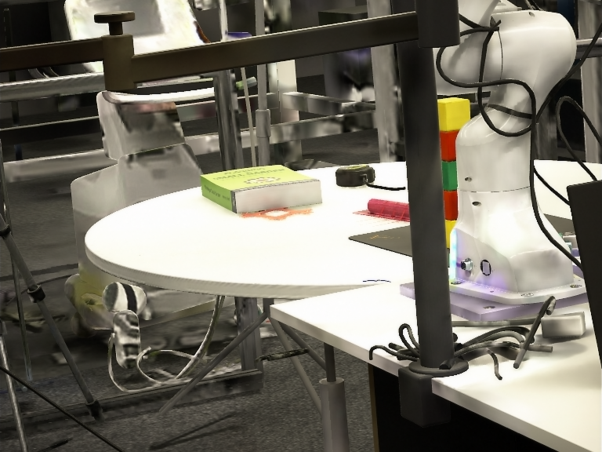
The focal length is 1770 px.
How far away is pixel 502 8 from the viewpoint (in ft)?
9.452

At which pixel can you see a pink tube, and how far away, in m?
(389,209), 3.313 m

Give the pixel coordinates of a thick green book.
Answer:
(234, 192)

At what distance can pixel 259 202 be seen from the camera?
11.384ft

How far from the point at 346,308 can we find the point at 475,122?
324mm

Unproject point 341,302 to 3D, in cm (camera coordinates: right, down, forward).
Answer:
(5.9, 11.2, 259.7)

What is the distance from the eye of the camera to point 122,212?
3569mm

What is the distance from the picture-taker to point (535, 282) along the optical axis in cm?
246.0

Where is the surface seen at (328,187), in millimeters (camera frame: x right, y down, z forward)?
(58, -79, 3687)

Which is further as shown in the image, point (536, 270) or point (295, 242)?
point (295, 242)

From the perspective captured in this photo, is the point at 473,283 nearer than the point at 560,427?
No

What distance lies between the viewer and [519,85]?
8.182 feet

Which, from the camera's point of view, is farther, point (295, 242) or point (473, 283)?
point (295, 242)

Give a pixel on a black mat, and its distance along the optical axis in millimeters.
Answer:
[400, 241], 3093 millimeters

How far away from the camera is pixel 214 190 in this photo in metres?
3.591

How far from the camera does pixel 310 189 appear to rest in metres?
3.497

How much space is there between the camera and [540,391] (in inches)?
82.63

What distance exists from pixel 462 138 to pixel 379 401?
1.285 ft

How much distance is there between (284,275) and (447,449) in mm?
651

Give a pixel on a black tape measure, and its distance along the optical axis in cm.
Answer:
(356, 176), 366.5 cm

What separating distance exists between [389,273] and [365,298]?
25.8 cm
